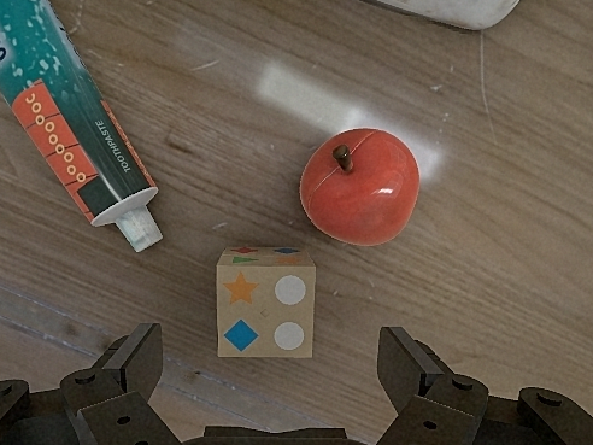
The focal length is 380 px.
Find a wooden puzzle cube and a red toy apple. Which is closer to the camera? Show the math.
Wooden puzzle cube: pixel (258, 325), depth ≈ 18.8 cm
Red toy apple: pixel (382, 181), depth ≈ 16.3 cm
Compare the depths: 16.3 < 18.8
Closer to the camera: red toy apple
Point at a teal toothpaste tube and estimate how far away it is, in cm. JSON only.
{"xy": [52, 105], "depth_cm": 17.6}
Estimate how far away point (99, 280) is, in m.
0.234
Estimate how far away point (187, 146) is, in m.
0.216
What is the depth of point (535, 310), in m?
0.237
